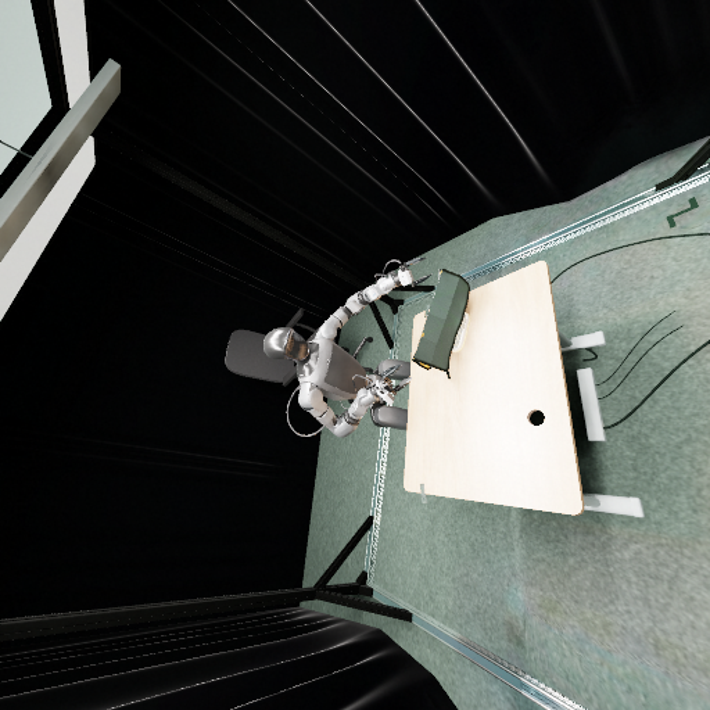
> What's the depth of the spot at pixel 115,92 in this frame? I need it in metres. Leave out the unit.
1.08
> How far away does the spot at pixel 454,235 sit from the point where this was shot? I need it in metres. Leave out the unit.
2.36
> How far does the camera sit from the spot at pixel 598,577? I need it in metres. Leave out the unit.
1.14
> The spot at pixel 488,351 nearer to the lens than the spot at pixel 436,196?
Yes
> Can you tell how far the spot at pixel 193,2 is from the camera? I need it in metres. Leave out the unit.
1.37
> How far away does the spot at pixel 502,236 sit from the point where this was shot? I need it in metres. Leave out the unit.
2.02
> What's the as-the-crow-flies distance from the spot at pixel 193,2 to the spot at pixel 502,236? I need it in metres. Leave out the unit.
2.01
